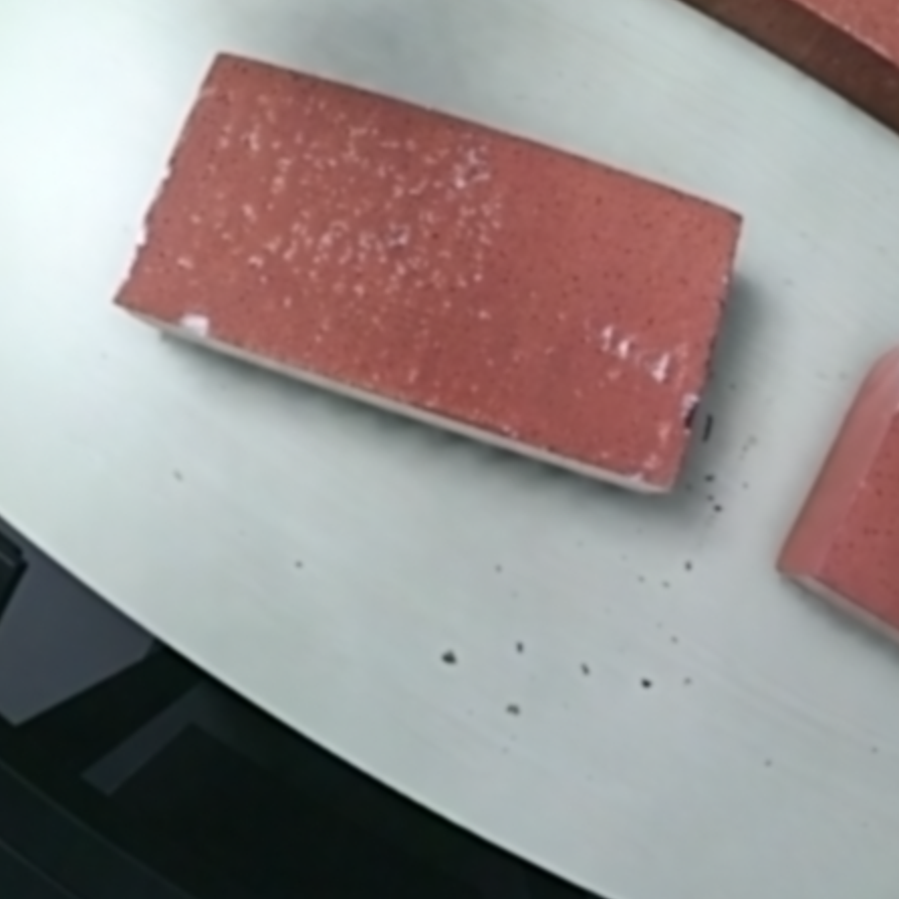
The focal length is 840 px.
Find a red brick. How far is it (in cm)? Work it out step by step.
Pixel: (422, 295)
Endpoints: (163, 175), (709, 357)
Apparent span = sqrt((709 - 163)^2 + (357 - 175)^2) = 576 px
Real span ≈ 23.5 cm
Depth = focal length * real span / apparent span = 840 * 23.5 / 576 = 34.3 cm
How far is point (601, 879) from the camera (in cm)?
32.5
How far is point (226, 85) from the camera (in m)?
0.344
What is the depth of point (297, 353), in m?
0.322
